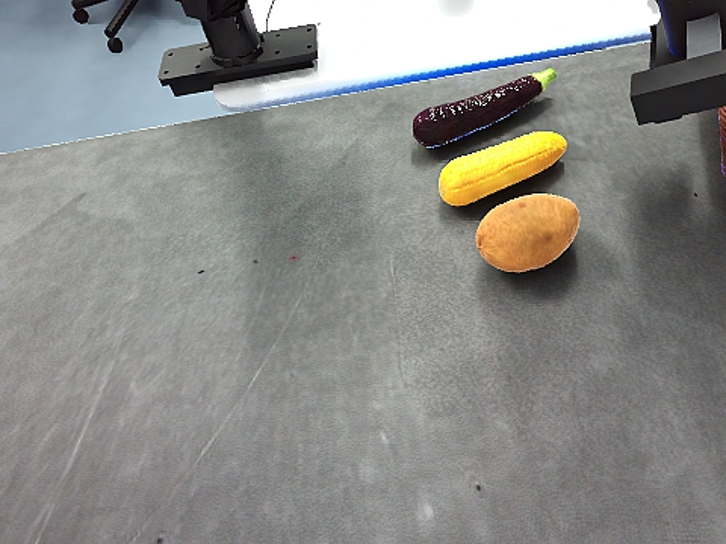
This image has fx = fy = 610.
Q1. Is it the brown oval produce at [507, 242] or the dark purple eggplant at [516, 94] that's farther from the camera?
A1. the dark purple eggplant

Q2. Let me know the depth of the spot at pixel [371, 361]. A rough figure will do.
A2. 49 cm

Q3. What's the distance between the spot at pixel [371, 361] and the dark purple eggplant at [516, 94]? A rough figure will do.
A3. 33 cm

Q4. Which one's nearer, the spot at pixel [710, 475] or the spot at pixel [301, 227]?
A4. the spot at pixel [710, 475]

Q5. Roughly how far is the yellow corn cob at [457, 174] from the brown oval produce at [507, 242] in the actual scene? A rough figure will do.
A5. 10 cm

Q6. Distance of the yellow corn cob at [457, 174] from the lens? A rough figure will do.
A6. 55 cm

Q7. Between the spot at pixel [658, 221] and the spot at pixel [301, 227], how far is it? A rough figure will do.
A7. 33 cm

